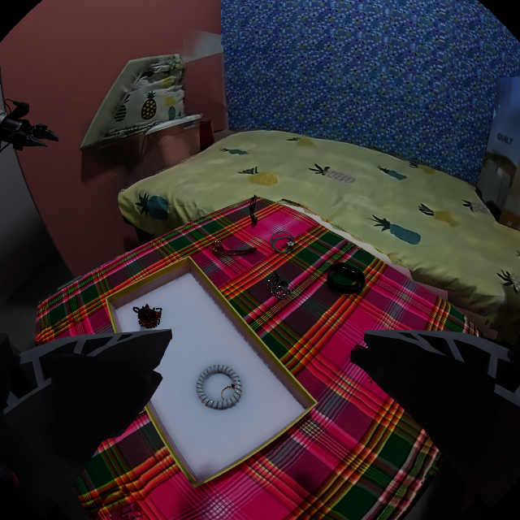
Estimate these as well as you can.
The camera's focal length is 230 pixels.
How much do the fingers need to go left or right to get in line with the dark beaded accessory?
left: 6.4 in

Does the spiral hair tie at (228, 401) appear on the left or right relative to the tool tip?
left

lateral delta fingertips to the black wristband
right: 6.1 in

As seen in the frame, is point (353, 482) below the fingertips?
yes

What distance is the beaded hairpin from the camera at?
approximately 14.3 in

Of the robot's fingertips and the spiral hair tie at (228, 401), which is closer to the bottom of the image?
the spiral hair tie at (228, 401)

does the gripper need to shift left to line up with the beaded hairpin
no

